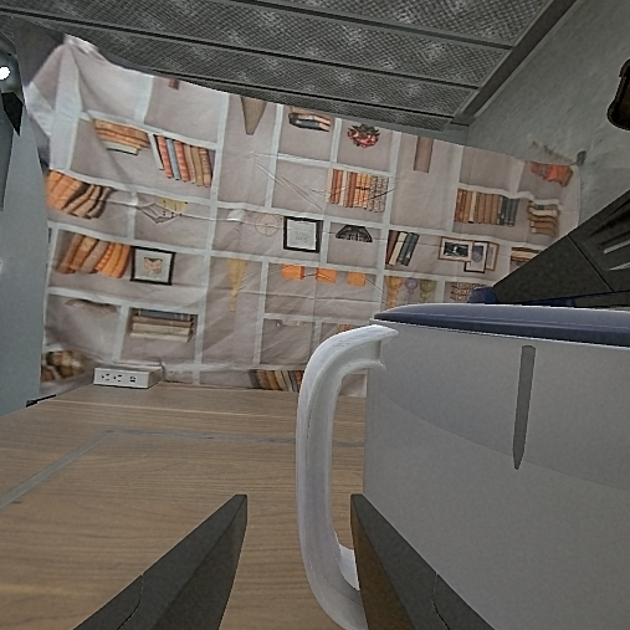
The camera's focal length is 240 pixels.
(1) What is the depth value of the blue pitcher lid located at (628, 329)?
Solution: Roughly 6.7cm.
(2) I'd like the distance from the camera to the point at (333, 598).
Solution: Estimated at 12.3cm.
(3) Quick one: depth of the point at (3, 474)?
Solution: About 31.8cm.
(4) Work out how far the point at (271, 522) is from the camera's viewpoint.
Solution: I'd estimate 29.1cm.
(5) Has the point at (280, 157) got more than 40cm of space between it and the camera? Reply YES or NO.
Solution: YES.
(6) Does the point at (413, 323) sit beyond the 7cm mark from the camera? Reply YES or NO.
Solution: YES.
